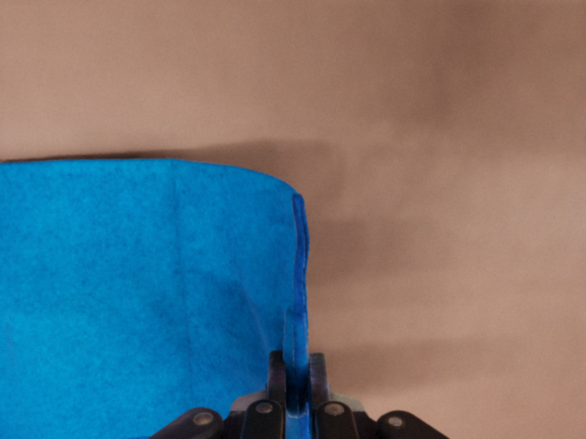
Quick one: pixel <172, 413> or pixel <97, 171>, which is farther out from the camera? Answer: pixel <172, 413>
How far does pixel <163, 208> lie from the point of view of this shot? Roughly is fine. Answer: about 23cm
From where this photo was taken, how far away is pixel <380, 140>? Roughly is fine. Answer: about 27cm
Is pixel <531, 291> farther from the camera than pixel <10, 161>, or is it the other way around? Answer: pixel <531, 291>
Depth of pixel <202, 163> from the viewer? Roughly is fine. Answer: about 22cm
